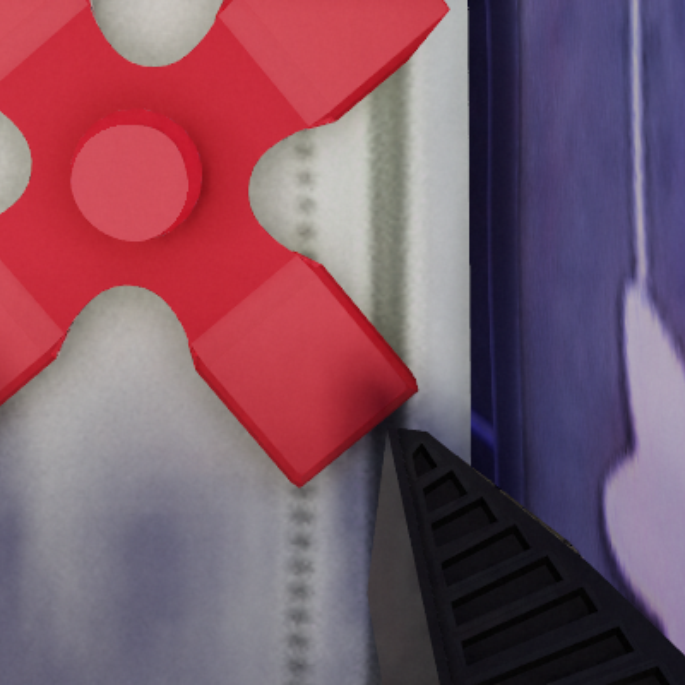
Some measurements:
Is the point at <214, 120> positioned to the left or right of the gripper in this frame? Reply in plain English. Going by the photo, right.
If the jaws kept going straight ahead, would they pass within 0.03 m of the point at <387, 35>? No.
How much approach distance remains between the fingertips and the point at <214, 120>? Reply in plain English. Estimated 0.094 m.
